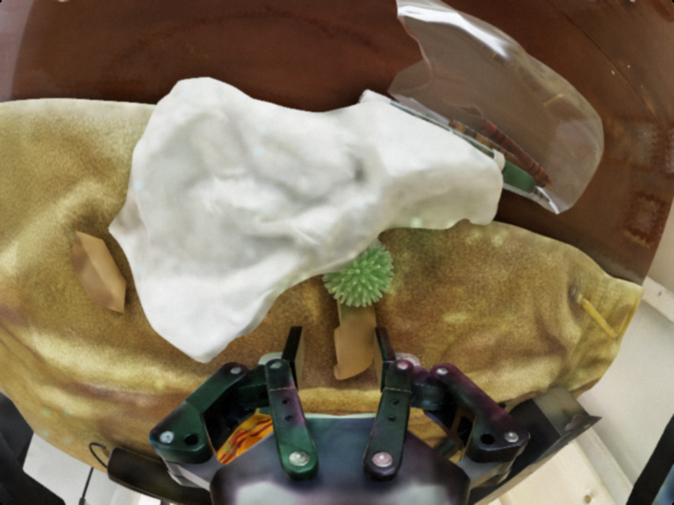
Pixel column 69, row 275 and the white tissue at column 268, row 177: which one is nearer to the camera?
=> The white tissue at column 268, row 177
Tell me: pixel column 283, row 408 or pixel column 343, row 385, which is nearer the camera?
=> Pixel column 283, row 408
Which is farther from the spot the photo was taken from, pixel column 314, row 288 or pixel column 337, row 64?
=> Pixel column 314, row 288
